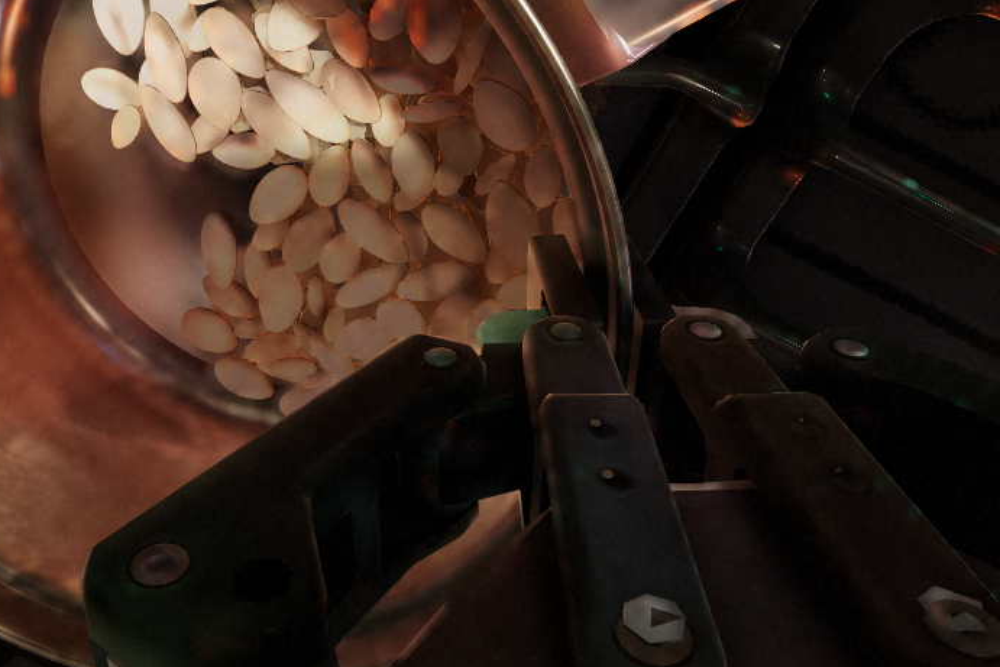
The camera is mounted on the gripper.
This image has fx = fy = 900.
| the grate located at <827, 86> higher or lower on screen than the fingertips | higher |
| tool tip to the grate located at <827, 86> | 0.118 m |
